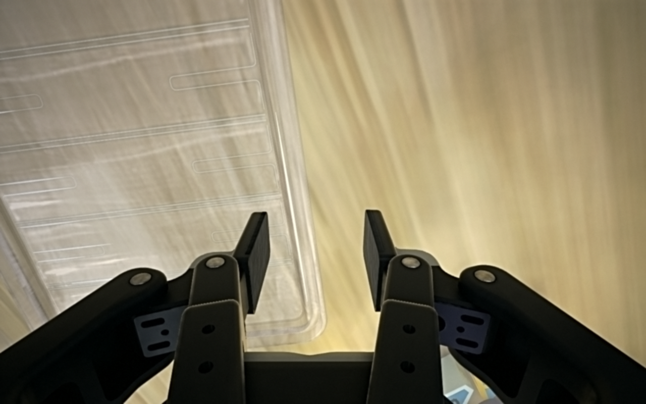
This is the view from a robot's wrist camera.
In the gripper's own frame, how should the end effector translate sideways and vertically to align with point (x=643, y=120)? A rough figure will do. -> 21 cm to the right and 3 cm up.
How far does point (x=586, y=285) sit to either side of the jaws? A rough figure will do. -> 21 cm to the right.
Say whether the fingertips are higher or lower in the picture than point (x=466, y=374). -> Higher.
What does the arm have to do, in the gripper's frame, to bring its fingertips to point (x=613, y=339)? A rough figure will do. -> 26 cm to the right, 16 cm down and 9 cm forward.
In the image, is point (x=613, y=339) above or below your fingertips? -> Below.
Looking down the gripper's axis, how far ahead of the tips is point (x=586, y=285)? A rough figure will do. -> Roughly 9 cm.
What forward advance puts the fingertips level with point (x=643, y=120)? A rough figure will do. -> Roughly 10 cm.
